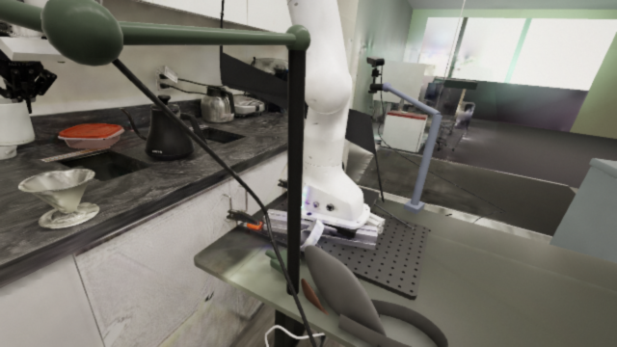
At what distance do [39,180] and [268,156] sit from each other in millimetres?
649

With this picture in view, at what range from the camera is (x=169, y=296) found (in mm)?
774

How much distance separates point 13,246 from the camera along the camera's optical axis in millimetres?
457

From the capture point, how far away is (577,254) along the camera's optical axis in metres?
0.757

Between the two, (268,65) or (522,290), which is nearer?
(522,290)

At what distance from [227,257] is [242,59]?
4.559ft

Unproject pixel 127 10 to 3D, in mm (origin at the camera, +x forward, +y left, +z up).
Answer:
(1036, 710, 642)

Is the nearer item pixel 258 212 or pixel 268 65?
pixel 258 212

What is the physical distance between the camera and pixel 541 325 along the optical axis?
53.2cm

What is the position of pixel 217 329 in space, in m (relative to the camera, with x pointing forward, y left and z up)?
(1.042, 0.360, -0.616)

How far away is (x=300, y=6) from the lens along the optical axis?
0.559 metres

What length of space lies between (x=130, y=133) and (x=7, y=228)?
2.206 ft

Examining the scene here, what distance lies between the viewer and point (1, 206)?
558mm

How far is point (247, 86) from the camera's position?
0.776 metres

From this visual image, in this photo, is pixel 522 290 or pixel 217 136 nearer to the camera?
pixel 522 290

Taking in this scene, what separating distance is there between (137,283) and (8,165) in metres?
0.512

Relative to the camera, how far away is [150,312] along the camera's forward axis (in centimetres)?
72.9
